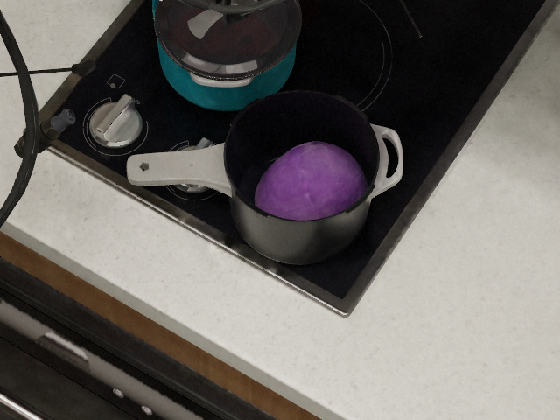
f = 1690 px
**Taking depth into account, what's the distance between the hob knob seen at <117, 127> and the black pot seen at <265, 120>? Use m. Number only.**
0.13

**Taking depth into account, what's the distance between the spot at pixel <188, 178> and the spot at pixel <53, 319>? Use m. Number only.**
0.25

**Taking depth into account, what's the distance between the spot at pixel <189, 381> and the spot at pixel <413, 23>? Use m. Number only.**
0.46

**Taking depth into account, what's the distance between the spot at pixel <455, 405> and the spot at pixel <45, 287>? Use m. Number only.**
0.39

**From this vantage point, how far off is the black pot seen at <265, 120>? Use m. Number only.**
1.28

